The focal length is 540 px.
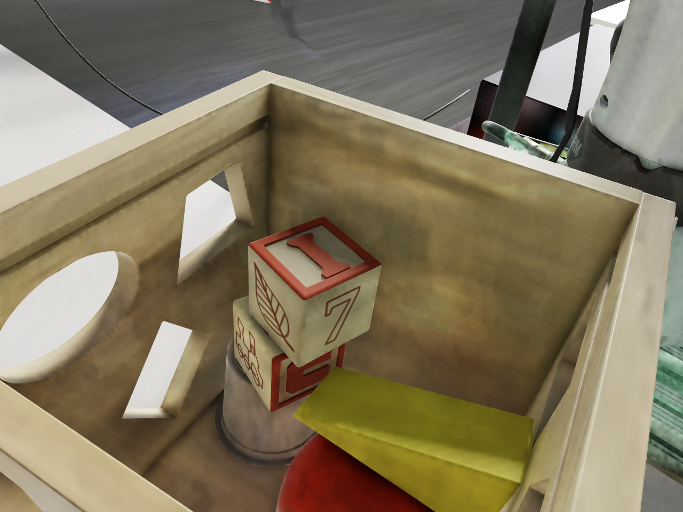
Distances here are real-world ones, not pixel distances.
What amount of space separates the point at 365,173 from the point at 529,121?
0.569 m

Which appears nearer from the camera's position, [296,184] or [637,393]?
[637,393]

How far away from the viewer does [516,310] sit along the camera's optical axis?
184 millimetres

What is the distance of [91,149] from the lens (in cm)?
13.9

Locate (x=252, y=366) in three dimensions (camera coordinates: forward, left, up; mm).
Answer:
(190, 32, -39)

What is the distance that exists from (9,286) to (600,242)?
6.14 inches

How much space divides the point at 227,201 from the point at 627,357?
0.312 metres

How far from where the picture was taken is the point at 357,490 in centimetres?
15.0

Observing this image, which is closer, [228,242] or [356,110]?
[356,110]

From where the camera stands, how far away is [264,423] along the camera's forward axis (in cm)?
20.9

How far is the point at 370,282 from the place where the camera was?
0.165 metres

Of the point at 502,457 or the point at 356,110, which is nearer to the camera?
the point at 502,457

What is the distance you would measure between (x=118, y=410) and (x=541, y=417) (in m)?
0.136

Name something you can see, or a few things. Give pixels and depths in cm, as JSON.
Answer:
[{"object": "yellow block", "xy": [376, 431], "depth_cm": 15.2}, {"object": "letter block", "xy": [311, 300], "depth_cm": 15.1}]

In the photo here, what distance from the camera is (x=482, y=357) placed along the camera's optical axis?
0.664 ft

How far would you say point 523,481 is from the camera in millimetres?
135

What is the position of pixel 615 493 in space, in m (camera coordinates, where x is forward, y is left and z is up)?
(0.079, -0.040, -0.035)

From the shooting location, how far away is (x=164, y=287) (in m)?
0.177
